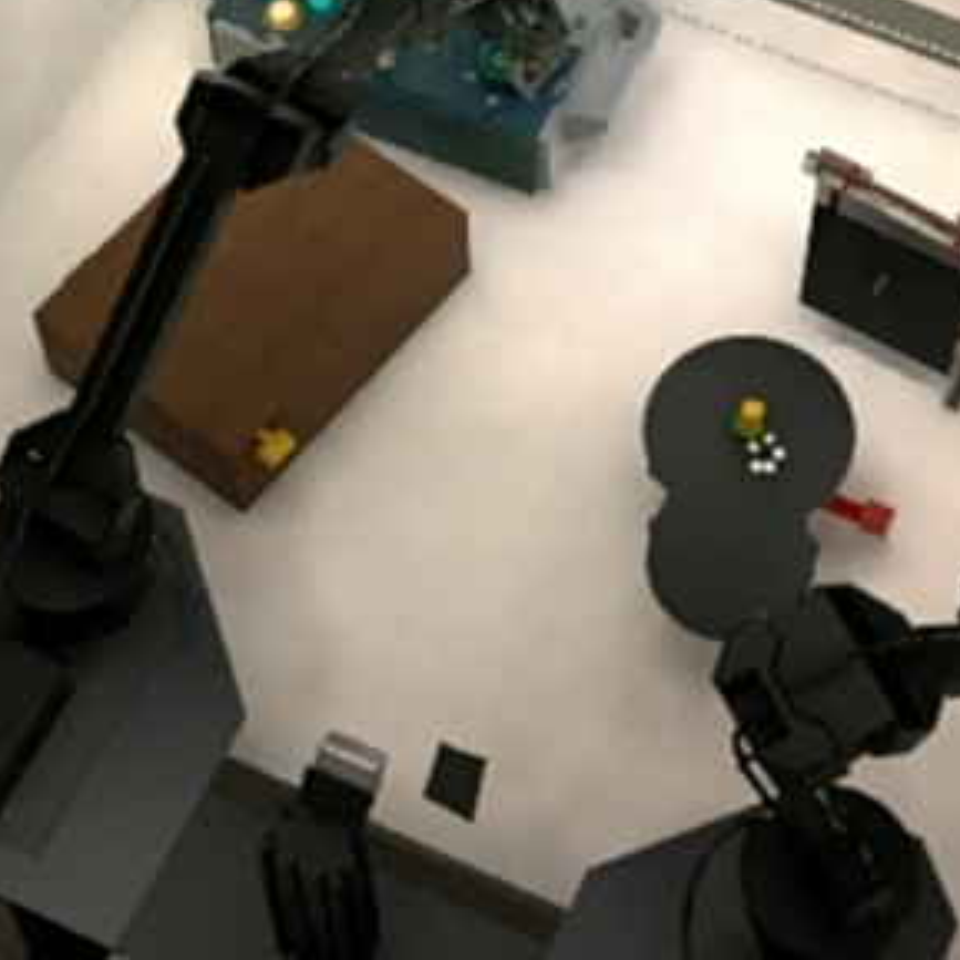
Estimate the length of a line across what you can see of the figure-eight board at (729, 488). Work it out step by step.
Real span ≈ 13.2 cm
Edges: (665, 488), (837, 488)
Span in pixels = 837 - 665 = 172 px
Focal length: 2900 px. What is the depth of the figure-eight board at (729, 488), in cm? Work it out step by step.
Distance = focal length × real span / span in pixels = 2900 × 13.2 / 172 = 222.6 cm
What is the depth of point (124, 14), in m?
2.582
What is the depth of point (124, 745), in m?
2.083
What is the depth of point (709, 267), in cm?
245.0
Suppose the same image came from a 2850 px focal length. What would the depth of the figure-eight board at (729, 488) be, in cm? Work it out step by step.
Distance = focal length × real span / span in pixels = 2850 × 13.2 / 172 = 218.7 cm
